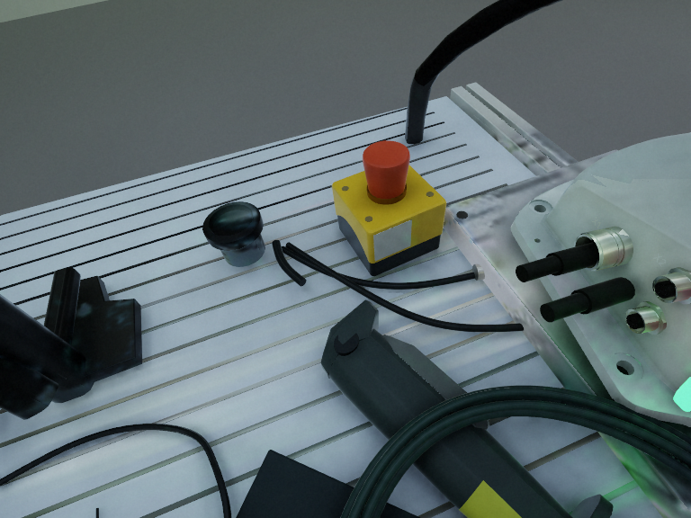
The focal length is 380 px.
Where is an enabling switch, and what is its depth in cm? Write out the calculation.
Location: (377, 370)
Opposite edges: (354, 405), (413, 345)
Size in the image = √((413 − 354)² + (405 − 345)²) = 84 px
True size ≈ 5.5 cm
Depth = focal length × true size ÷ size in the image = 380 × 5.5 ÷ 84 = 24.9 cm
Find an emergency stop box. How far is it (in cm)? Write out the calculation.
Location: (378, 209)
Opposite edges: (362, 170), (420, 256)
Size in the image = √((420 − 362)² + (256 − 170)²) = 104 px
True size ≈ 9.3 cm
Depth = focal length × true size ÷ size in the image = 380 × 9.3 ÷ 104 = 34.0 cm
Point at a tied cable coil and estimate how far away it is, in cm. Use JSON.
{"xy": [566, 403], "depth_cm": 21.2}
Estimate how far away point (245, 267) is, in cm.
36.1
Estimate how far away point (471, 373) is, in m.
0.275
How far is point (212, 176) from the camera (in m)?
0.460
